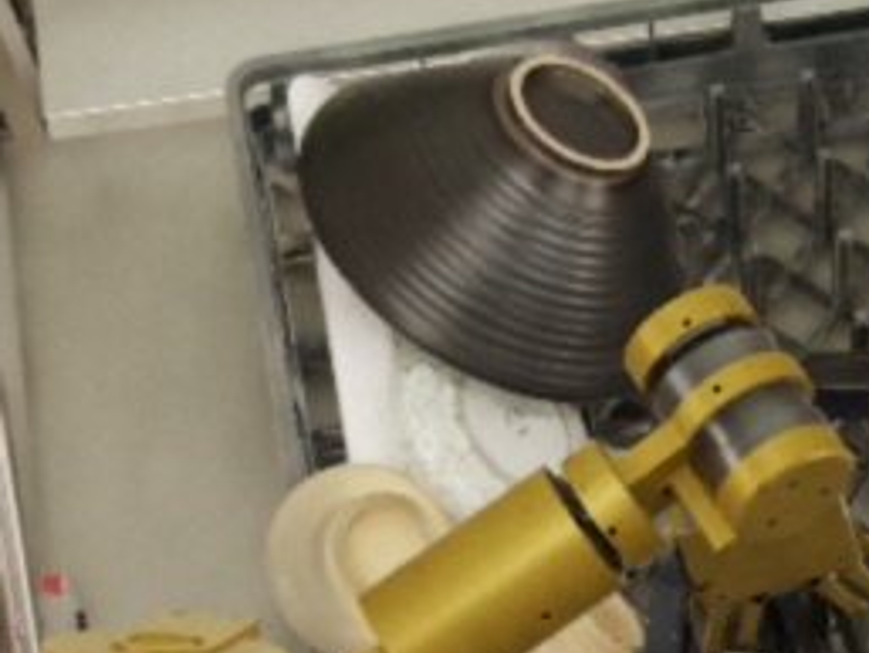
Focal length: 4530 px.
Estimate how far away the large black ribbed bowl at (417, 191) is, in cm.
250.3
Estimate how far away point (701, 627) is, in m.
2.337
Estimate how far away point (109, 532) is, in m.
2.506
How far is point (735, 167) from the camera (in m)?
2.502
